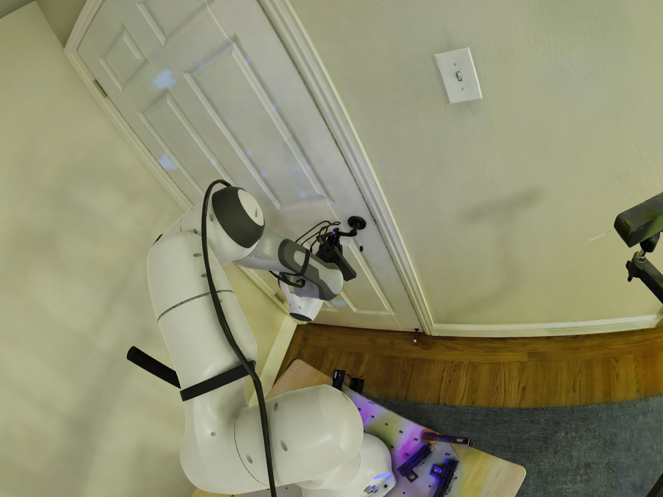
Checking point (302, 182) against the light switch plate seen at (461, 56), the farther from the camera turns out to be point (302, 182).
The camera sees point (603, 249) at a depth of 28 inches.
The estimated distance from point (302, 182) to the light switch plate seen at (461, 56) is 24 inches.
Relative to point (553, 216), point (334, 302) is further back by 34 inches.
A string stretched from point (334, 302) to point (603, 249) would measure 51 inches.
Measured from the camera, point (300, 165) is 35 inches away.
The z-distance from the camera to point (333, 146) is 32 inches.
